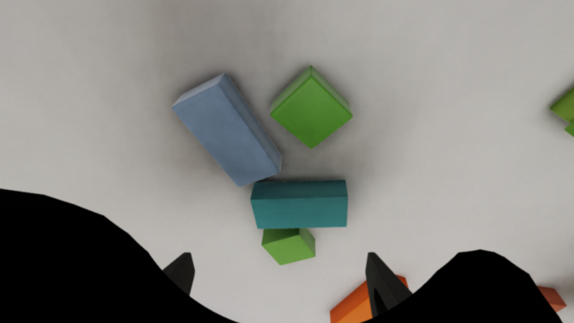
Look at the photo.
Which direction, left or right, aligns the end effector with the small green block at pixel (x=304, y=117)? right
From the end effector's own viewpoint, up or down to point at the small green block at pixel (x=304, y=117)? up
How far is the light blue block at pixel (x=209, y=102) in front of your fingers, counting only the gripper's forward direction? around 28 mm
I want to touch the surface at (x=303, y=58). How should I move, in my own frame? 11 mm right; 88 mm up; 39 mm forward
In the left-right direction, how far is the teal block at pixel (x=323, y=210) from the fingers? 24 mm right
